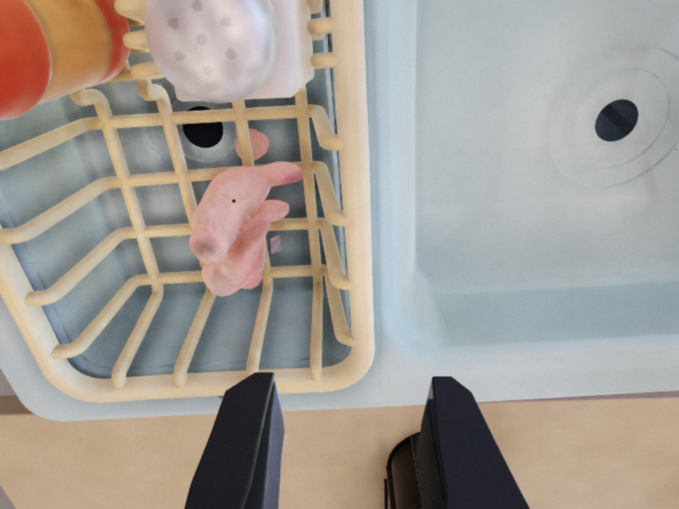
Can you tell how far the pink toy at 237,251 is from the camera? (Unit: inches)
7.5
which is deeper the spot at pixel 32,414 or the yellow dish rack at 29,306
spot at pixel 32,414
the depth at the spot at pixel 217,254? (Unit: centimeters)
17.1
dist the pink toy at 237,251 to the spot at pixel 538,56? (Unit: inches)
5.7
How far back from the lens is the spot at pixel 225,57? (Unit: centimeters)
8.6
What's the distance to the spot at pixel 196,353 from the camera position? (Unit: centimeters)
19.8
